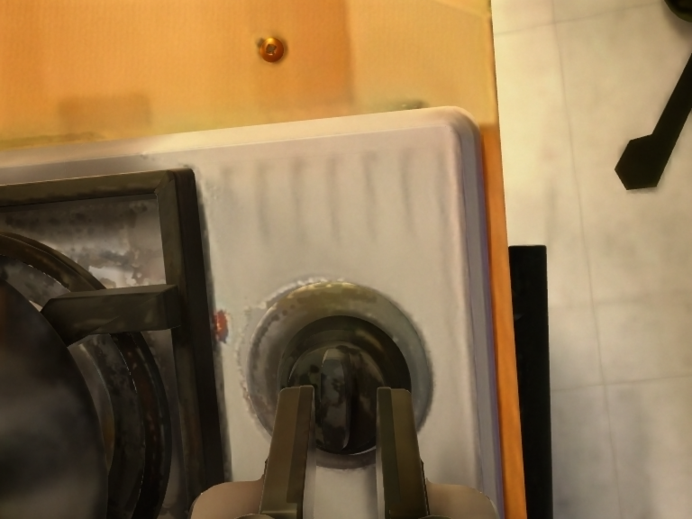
(1) How much distance separates the camera from pixel x=557, y=179? In mm, please.
Solution: 731
(2) Can you tell how far pixel x=496, y=294 is from the camera? In mm, please.
Solution: 187
(3) Tell me if pixel x=465, y=135 is nearer to the camera than 300 millimetres. True or false?
Solution: true
(4) which one closer to camera, pixel x=539, y=237 or pixel x=370, y=344?
Solution: pixel x=370, y=344
(5) Check whether the distance from the camera to pixel x=488, y=206 is below 240 millimetres. True or false?
Solution: true
(6) Looking at this photo, what's the depth of pixel x=495, y=287? In mm, please.
Solution: 187
